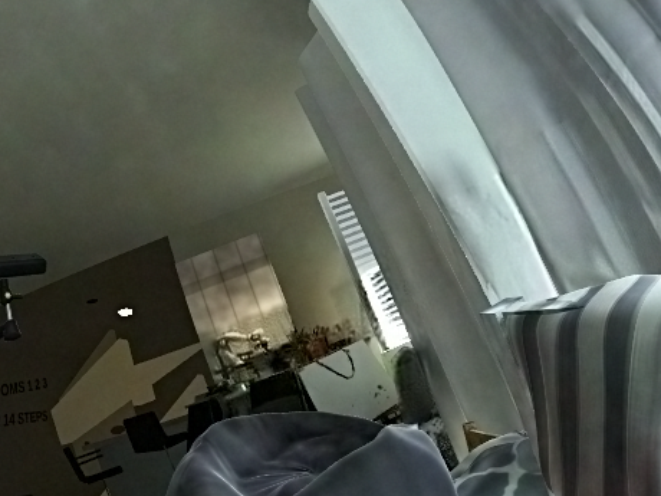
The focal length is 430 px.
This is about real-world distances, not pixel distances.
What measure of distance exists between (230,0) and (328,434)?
1.765 m

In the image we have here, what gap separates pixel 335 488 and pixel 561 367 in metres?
0.171

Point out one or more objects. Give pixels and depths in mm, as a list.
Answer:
- grey striped cloth (617, 378): 165 mm

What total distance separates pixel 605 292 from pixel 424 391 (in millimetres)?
1672

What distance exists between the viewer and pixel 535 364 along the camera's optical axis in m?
0.260

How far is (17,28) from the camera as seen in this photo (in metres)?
1.133

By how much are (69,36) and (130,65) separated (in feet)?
1.099

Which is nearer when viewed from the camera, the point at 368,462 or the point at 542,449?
the point at 368,462

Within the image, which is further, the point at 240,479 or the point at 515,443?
the point at 515,443

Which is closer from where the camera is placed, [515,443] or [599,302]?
[599,302]

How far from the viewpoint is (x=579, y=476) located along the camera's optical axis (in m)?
0.201

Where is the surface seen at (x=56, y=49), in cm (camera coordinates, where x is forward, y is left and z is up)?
(132.8, 106.7, 79.4)

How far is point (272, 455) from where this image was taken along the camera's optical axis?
0.219 m

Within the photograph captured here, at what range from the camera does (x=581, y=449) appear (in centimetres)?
20.0

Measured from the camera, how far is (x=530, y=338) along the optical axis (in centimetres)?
26.2

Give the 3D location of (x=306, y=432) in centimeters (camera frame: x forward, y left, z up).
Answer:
(24.8, 1.4, -11.3)

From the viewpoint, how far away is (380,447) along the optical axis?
14.7 cm

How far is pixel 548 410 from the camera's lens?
9.72 inches
